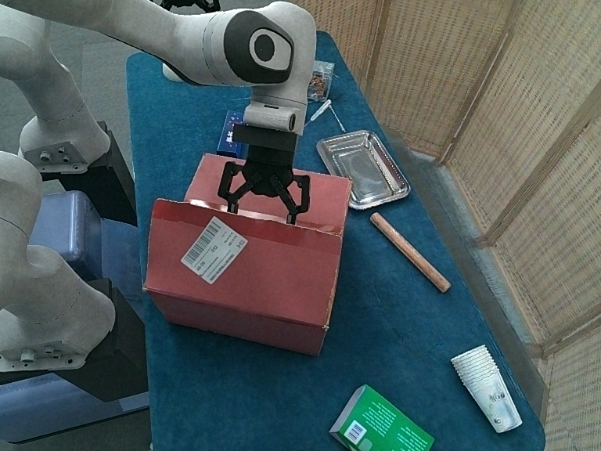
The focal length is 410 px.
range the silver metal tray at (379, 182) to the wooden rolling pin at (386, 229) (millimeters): 165
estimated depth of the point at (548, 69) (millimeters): 1391
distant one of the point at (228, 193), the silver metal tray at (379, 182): silver metal tray at (379, 182)
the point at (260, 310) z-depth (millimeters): 691
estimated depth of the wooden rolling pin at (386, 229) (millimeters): 982
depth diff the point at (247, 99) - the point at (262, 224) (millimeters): 599
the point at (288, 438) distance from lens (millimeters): 743
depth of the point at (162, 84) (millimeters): 1269
